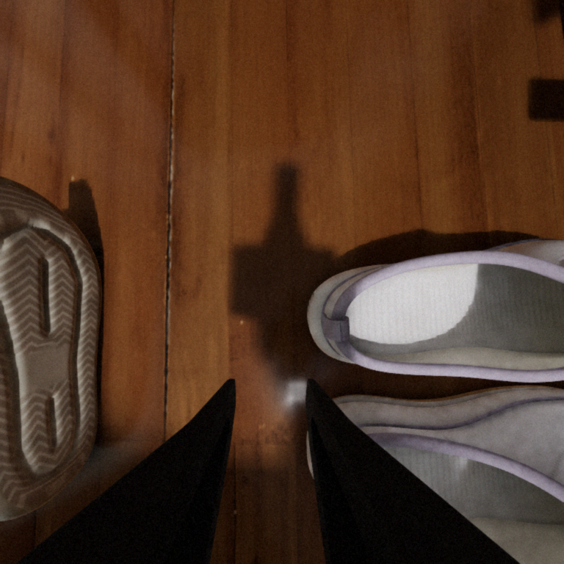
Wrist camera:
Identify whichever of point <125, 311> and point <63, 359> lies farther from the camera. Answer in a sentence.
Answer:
Point <125, 311> is more distant.
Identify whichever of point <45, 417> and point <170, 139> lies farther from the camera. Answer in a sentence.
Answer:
Point <170, 139> is more distant.
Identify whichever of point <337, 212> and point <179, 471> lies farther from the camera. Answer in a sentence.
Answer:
Point <337, 212> is more distant.
